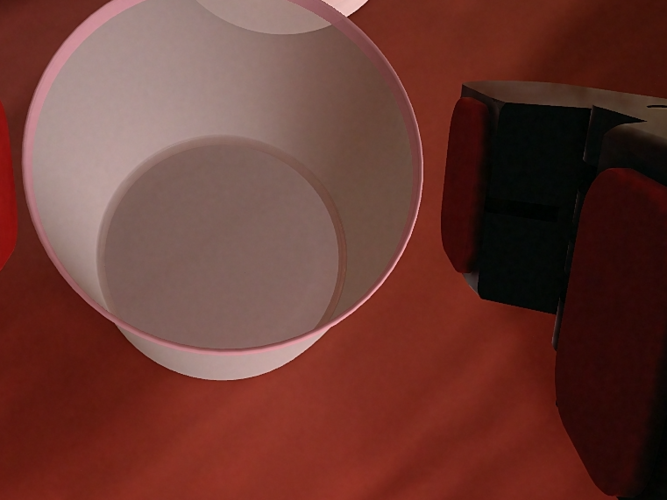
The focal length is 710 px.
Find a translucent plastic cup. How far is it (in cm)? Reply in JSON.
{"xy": [141, 106], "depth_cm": 22.3}
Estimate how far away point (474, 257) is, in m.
0.139
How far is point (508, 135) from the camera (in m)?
0.127
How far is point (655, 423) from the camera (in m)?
0.070
